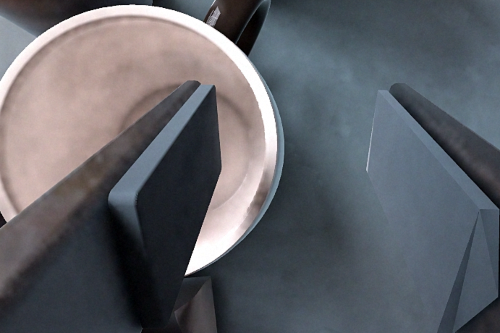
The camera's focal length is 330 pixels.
> How far is it from the fingertips to the spot at 332,149?
0.096 meters
> Forward gap along the tool axis between gripper tips and the spot at 289,219?
0.062 meters
> How far is the spot at 97,64 from where the fingertips are?
0.082 meters
> Gripper aimed at the spot at 289,219, within 0.034 meters? (yes/no)
No
